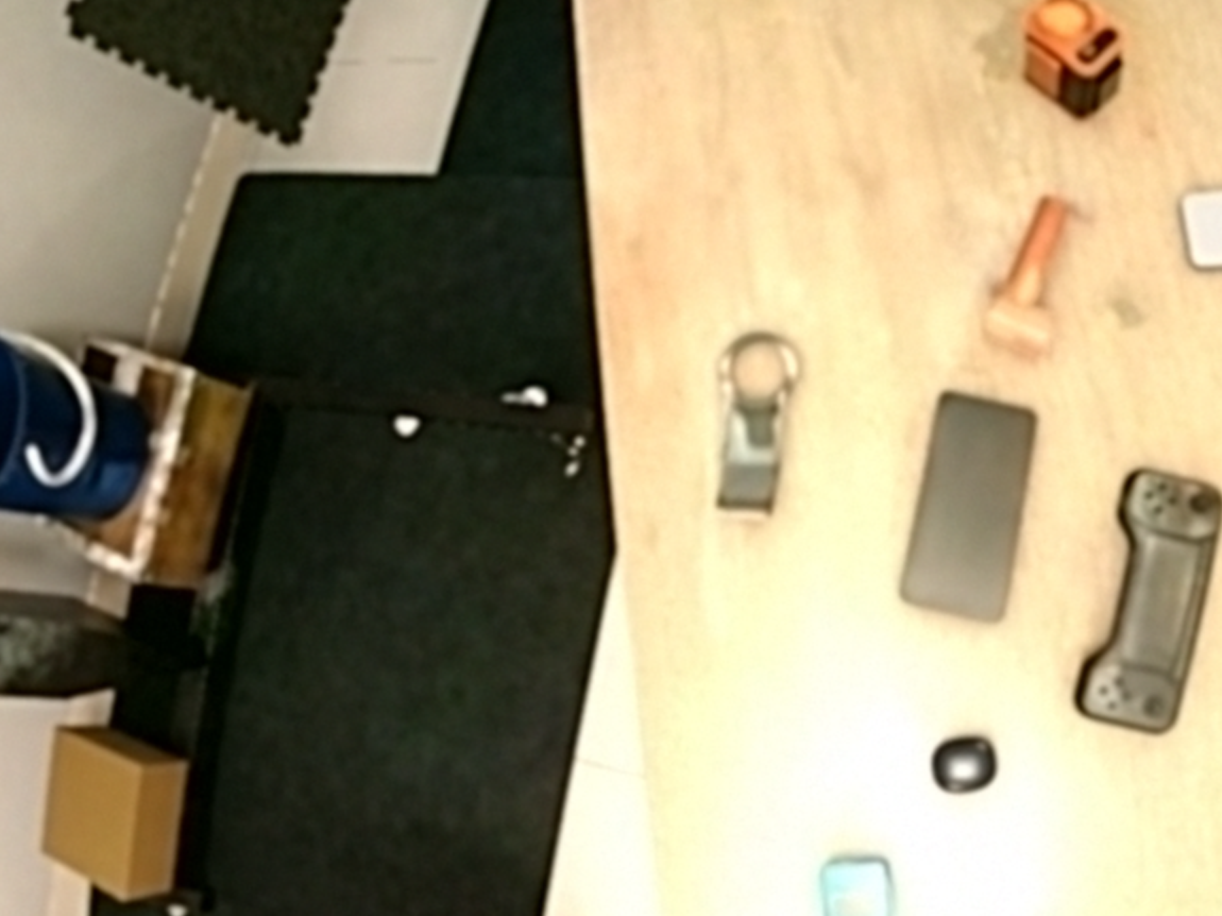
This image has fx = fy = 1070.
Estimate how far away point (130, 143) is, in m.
1.745
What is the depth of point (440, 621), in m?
1.763
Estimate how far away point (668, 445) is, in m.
0.896
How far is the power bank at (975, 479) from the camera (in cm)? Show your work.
Real size ≈ 17.2 cm
Opposite edges: (949, 613), (992, 397)
Size in pixels = sqrt((992 - 949)^2 + (613 - 397)^2) = 220 px
Depth = focal length * real size / size in pixels = 1070 * 17.2 / 220 = 83.7 cm
